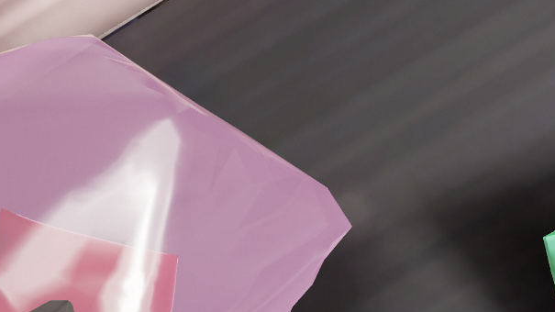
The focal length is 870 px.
> Need depth of the spot at pixel (322, 181) from the camera. (Unit: inches) Roughly is fine. Return JSON.
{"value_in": 8}
> What's the range from the camera to the spot at pixel (356, 140) (inches)? Roughly is fine. Return JSON.
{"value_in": 8}
> How far away from the viewer does the spot at pixel (279, 136) sit (inches)? Roughly is fine. Return JSON.
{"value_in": 9}
> Say the depth of the spot at pixel (551, 158). (Unit: inches) Roughly is fine. Return JSON.
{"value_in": 8}
> So how far away from us is the spot at pixel (484, 230) in this picture (inches)? Roughly is fine. Return JSON.
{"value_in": 8}
> So how far away from us is the spot at pixel (354, 39) in this picture (inches)? Roughly is fine. Return JSON.
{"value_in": 8}
> How far away does the spot at pixel (340, 79) sit from the point where this was shot (inches)? Roughly is fine. Return JSON.
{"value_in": 8}
> Tell me how far it is between the spot at pixel (340, 79) and the spot at pixel (551, 158). (Unit: inches) Roughly is fine. Return JSON.
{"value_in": 2}
